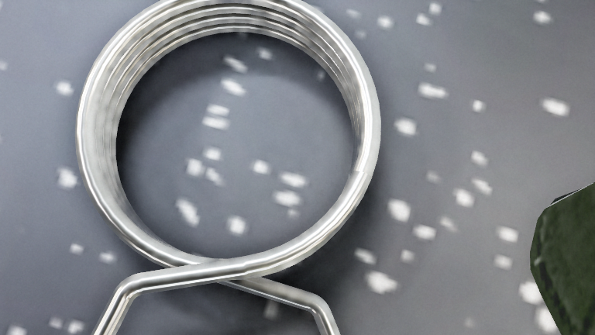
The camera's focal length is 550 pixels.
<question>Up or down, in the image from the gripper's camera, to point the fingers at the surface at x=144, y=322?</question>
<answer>Shift down, then it points at the surface at x=144, y=322.</answer>
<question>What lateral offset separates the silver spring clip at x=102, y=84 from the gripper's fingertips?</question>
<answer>30 mm to the left or so.</answer>
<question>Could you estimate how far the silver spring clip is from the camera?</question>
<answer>That's 106 mm.</answer>
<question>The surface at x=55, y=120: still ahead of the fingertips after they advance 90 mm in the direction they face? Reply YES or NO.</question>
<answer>NO.</answer>
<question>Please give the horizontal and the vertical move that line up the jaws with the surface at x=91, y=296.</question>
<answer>That's 35 mm to the left and 37 mm down.</answer>
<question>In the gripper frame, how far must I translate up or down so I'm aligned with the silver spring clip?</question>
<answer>About 4 mm up.</answer>
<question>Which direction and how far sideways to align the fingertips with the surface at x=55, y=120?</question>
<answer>Approximately 46 mm to the left.</answer>
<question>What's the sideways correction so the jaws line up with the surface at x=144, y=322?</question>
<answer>Roughly 24 mm to the left for the surface at x=144, y=322.</answer>
